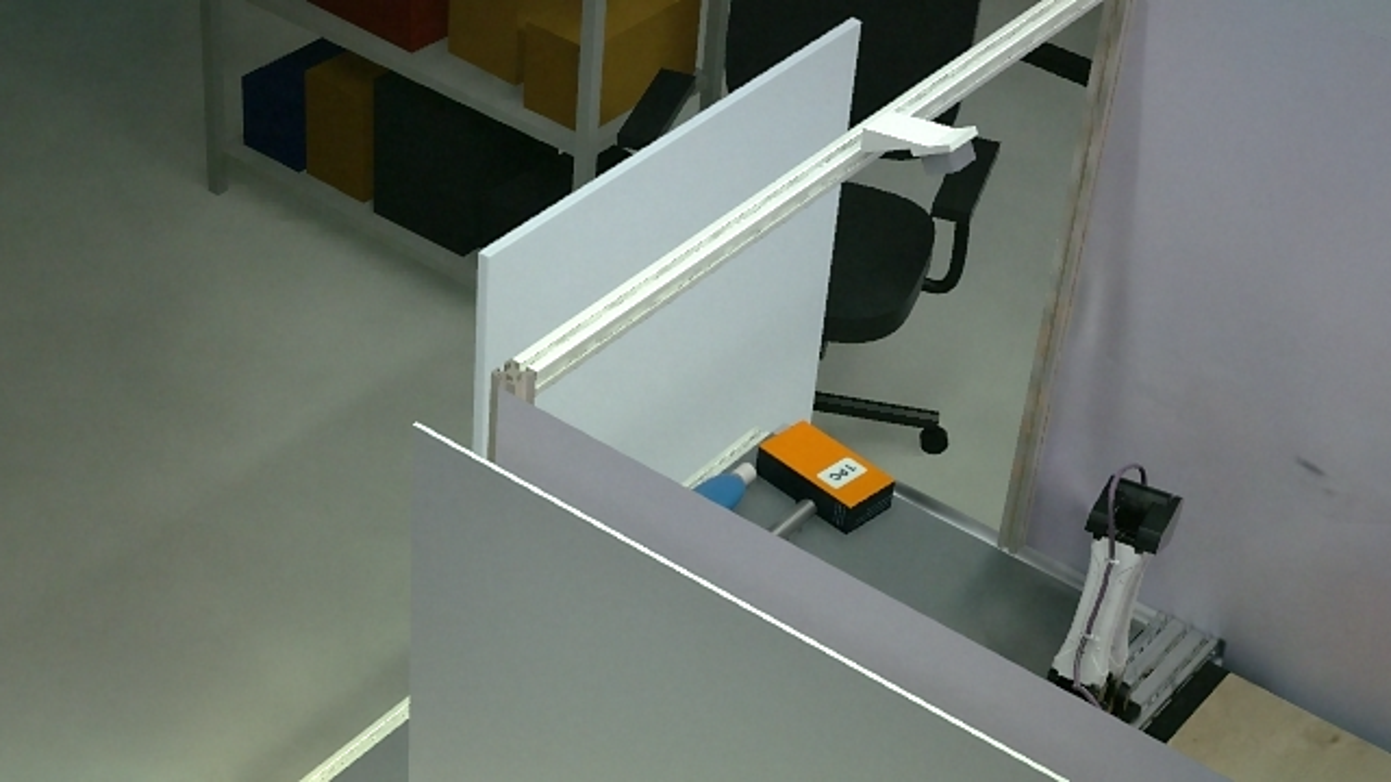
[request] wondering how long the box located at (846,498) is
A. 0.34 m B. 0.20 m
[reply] B.
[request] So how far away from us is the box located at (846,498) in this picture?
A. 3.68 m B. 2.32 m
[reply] A.
